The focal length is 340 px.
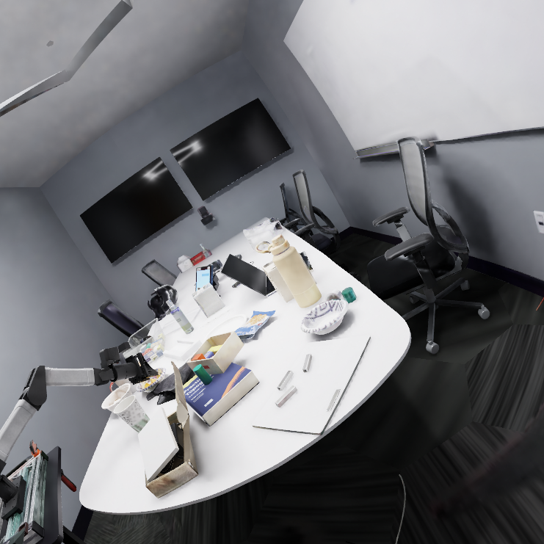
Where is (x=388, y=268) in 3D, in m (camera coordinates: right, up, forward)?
(0.660, 0.028, 1.849)

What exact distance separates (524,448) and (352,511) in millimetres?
722

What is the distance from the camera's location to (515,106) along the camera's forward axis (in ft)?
3.394

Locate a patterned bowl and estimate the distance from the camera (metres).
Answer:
[325,311], 1.028 metres

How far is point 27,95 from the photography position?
1.408 meters

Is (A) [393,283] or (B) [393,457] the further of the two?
(A) [393,283]

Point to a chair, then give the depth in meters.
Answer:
(399, 269), 1.770 meters

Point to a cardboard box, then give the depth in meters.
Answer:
[169, 481], 0.627 meters

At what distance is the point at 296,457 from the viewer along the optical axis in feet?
5.002

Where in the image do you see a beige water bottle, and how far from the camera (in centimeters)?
[291,259], 111.9 centimeters

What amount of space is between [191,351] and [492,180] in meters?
1.710

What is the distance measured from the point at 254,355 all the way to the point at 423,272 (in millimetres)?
957

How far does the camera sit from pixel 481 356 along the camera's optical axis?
4.736ft

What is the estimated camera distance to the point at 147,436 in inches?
30.83

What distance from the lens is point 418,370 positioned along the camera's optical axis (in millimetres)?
1634

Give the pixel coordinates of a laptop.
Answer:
(245, 274)

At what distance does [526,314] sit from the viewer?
1.471 meters

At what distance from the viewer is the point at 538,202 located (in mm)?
1244

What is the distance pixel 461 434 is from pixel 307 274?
0.933 metres

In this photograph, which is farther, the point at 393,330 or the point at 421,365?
the point at 421,365

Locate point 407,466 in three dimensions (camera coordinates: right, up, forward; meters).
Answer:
(0.580, -0.776, 1.164)
